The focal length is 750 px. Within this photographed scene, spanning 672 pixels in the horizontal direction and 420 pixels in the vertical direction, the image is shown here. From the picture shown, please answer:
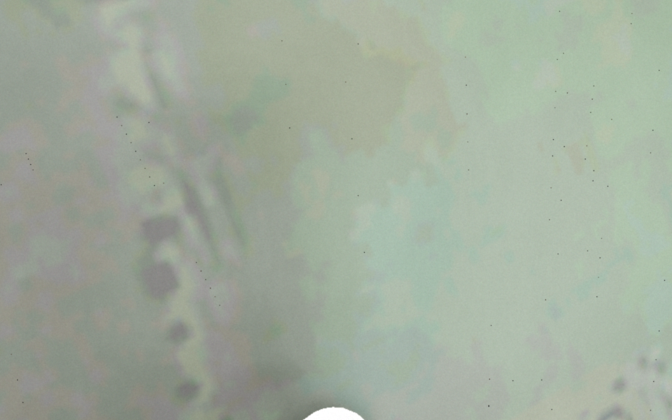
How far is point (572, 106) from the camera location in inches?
8.19

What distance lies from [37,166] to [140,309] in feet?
0.127

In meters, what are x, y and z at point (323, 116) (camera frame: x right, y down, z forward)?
(-0.003, -0.023, 0.185)

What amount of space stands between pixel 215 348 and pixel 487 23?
0.110m

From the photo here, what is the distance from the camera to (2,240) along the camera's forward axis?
0.162 metres

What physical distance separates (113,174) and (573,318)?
0.127 meters

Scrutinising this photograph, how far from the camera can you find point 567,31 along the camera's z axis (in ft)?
0.683

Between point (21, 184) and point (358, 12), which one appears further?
point (358, 12)

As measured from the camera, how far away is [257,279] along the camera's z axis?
179 millimetres

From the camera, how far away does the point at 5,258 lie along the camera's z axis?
0.530 feet

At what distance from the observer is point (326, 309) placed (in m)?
0.184

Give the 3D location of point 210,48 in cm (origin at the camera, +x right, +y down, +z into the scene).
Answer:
(-3.0, -3.8, 17.7)

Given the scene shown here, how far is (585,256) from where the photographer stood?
8.20 inches

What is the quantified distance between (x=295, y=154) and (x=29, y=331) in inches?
2.84

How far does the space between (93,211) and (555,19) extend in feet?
0.436

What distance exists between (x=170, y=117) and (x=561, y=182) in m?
0.107

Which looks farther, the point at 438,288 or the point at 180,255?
the point at 438,288

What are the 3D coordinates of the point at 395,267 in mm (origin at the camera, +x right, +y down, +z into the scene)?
(15, 14, 190)

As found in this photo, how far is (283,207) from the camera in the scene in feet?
0.595

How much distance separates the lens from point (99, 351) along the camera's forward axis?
167 mm
